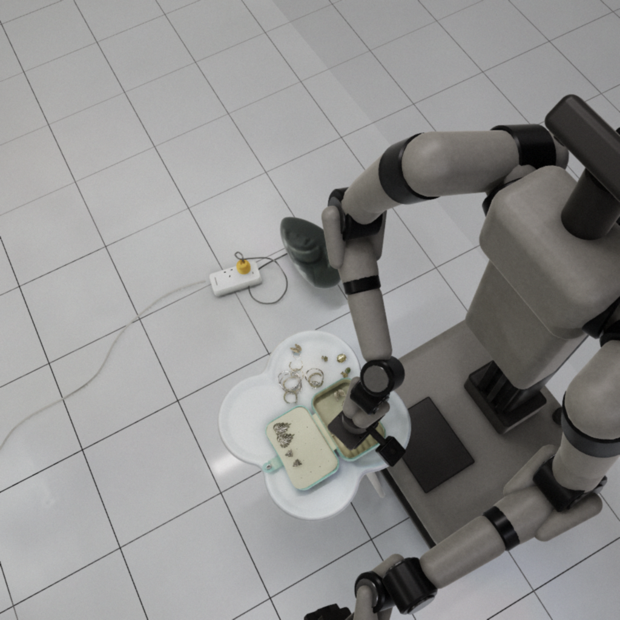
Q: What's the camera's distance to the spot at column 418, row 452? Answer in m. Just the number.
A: 1.62
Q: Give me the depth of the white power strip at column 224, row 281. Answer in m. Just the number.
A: 2.03
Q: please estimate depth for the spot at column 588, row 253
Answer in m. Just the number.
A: 0.77
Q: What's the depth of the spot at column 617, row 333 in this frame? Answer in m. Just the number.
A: 0.76
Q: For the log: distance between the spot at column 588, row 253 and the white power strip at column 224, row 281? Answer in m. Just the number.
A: 1.40
